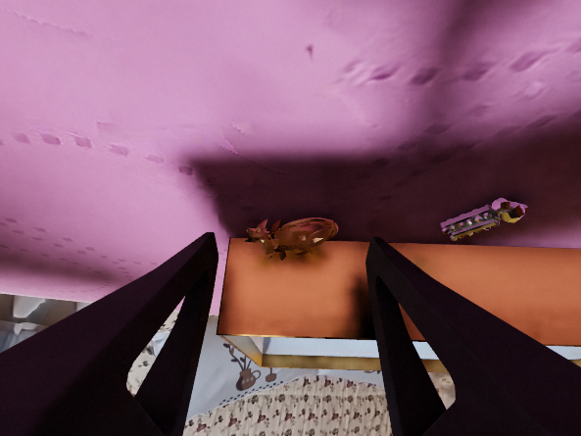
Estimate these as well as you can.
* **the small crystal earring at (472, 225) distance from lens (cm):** 11
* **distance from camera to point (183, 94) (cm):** 7
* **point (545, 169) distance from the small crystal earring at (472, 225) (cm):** 3
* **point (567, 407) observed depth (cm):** 4
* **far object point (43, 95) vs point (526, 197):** point (526, 197)
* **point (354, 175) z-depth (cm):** 9
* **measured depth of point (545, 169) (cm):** 8
